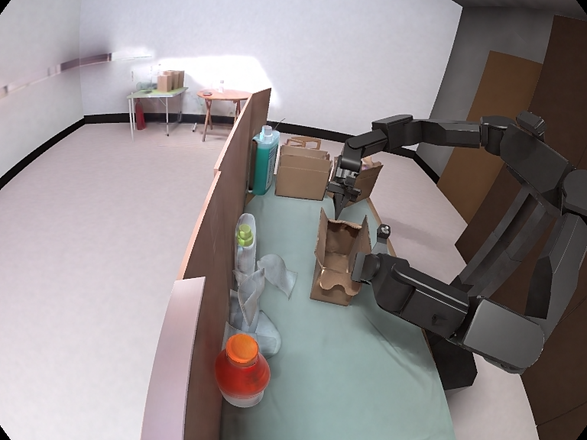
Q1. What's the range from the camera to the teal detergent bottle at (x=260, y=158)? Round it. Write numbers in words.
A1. Ninety-four centimetres

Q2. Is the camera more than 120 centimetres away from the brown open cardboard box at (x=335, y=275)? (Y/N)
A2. N

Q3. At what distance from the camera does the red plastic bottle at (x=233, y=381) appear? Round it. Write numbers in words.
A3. Twenty-nine centimetres

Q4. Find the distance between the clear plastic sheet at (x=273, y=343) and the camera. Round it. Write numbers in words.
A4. Fifty-six centimetres

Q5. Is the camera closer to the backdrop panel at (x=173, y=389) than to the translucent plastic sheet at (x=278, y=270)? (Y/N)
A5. Y

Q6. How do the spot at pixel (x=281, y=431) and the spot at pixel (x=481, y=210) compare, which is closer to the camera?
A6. The spot at pixel (x=281, y=431)

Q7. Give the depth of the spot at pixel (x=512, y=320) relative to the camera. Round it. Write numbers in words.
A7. Twenty-five centimetres

